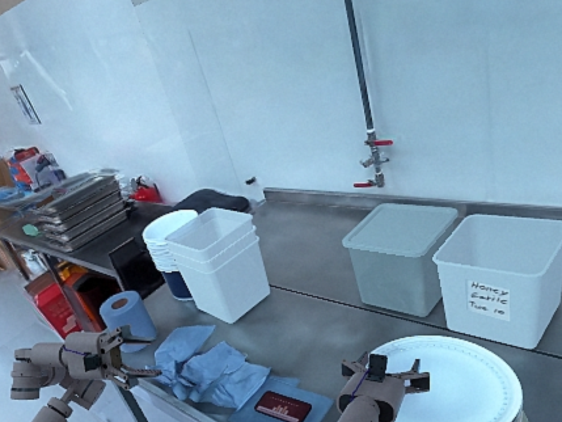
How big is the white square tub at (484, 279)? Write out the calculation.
Physical span ≈ 31.3 cm
Edge pixels: (437, 267), (561, 287)
Span in pixels = √((561 - 437)² + (287 - 267)²) = 126 px
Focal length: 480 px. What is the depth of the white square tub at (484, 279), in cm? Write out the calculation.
Depth = focal length × physical span / span in pixels = 480 × 31.3 / 126 = 119.2 cm
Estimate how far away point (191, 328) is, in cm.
167.2
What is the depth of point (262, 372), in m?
1.398
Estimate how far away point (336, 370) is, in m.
1.320
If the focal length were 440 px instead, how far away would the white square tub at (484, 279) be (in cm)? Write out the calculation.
Depth = focal length × physical span / span in pixels = 440 × 31.3 / 126 = 109.3 cm
